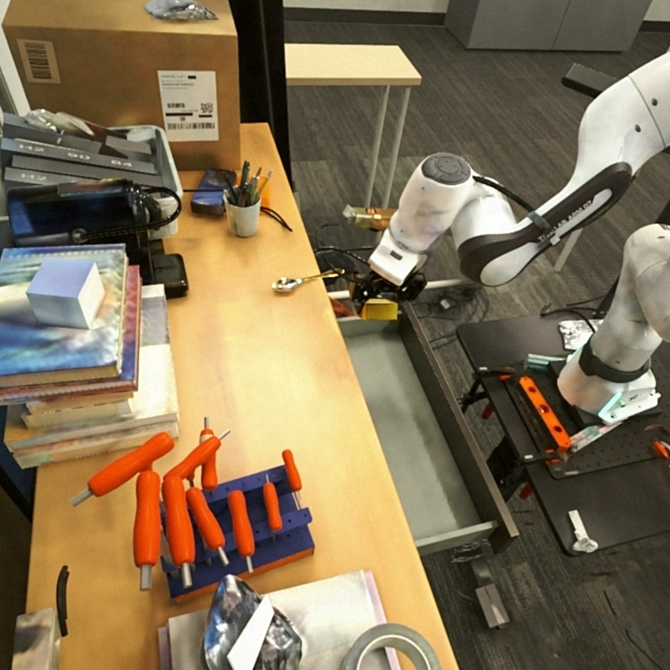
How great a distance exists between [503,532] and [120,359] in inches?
26.12

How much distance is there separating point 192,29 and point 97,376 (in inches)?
29.89

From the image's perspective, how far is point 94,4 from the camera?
1.137 m

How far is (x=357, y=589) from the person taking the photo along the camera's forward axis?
2.157 feet

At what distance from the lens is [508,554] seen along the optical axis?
1736 mm

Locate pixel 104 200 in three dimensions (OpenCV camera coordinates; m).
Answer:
(-0.363, -0.212, 0.889)

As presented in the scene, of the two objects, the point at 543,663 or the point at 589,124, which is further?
the point at 543,663

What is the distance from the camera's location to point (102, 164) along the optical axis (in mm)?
1029

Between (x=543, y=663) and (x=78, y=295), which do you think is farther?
(x=543, y=663)

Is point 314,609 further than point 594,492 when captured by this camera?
No

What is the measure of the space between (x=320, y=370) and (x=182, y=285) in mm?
308

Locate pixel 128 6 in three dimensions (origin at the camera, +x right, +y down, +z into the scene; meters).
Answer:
(-0.419, -0.670, 1.151)

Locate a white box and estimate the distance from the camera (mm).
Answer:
[64, 304], 724 mm

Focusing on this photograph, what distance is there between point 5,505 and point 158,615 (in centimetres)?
90.2

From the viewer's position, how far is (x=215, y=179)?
49.84 inches

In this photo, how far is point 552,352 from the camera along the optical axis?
1339 millimetres

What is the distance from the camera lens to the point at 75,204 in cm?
87.8

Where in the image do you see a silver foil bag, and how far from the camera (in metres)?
(254, 643), 0.565 metres

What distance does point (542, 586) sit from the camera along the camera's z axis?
1.679 meters

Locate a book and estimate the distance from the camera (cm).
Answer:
[5, 353], 72.0 cm
